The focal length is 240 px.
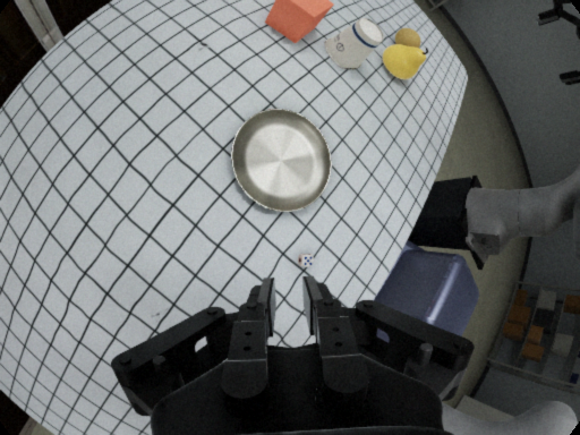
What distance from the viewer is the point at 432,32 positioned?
1.662 ft

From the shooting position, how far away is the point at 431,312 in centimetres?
41.4

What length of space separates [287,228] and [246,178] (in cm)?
8.3

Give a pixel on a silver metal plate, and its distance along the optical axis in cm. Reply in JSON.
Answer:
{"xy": [267, 162], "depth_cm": 30.7}

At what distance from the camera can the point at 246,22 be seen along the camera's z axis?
0.965 ft

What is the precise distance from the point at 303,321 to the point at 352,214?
172 millimetres

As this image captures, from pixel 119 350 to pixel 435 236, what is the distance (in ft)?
2.447

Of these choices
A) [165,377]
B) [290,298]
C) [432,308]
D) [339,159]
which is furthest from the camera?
[432,308]

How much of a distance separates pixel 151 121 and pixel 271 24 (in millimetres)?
244

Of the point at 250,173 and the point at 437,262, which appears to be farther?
the point at 437,262

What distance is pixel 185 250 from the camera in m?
0.268

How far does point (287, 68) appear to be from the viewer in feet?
1.050

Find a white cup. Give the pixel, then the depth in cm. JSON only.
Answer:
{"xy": [350, 43], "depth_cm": 31.0}

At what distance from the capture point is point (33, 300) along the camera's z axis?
179 mm

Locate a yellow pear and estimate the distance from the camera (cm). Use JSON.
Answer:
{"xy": [397, 59], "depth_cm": 36.3}

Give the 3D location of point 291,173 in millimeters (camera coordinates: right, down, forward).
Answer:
(2, -58, 319)

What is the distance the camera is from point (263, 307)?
109 mm

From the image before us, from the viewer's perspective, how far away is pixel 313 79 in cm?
33.6

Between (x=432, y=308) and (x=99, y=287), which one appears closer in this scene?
(x=99, y=287)

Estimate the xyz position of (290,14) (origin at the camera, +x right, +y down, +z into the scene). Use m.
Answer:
(0.001, -0.298, 0.271)
